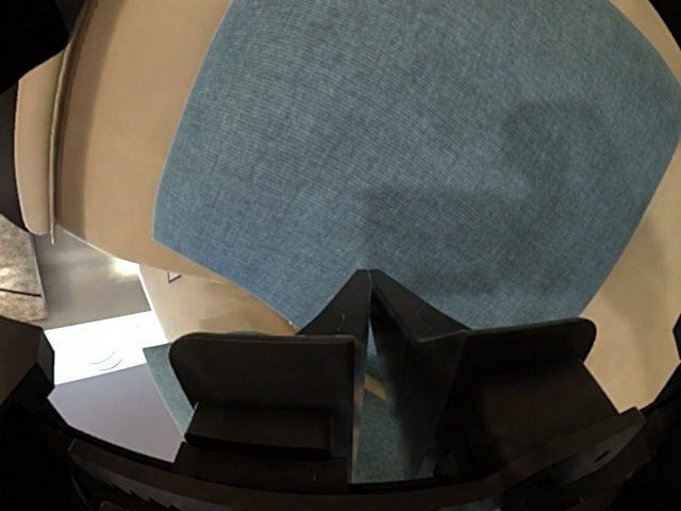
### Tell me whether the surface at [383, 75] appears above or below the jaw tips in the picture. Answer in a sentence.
The surface at [383, 75] appears above the jaw tips in the picture.

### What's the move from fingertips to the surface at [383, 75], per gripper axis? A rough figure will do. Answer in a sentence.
Relative to the gripper's fingertips, the surface at [383, 75] is positioned 1 centimetre to the right, 8 centimetres up and 5 centimetres forward.

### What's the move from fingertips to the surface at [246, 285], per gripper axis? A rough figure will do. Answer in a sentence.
Relative to the gripper's fingertips, the surface at [246, 285] is positioned 8 centimetres to the left, 6 centimetres down and 10 centimetres forward.

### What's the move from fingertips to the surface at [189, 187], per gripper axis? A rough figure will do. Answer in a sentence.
Relative to the gripper's fingertips, the surface at [189, 187] is positioned 11 centimetres to the left, 2 centimetres up and 8 centimetres forward.

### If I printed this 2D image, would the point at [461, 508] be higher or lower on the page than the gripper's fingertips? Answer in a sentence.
The point at [461, 508] is lower in the 2D image.

